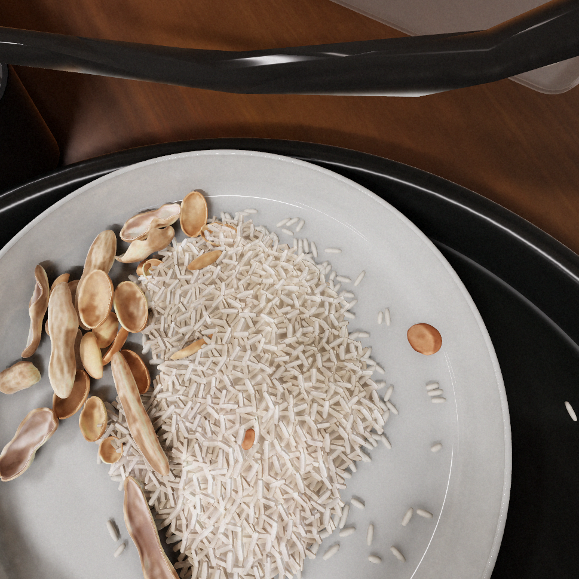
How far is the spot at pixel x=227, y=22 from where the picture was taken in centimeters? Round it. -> 19
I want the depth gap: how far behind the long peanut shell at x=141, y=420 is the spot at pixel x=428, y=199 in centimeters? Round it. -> 2
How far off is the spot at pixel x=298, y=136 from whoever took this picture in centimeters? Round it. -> 17
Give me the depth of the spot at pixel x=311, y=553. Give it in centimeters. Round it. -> 12
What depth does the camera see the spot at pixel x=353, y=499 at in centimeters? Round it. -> 13
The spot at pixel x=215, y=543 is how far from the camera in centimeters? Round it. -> 12
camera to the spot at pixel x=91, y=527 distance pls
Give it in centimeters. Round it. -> 12
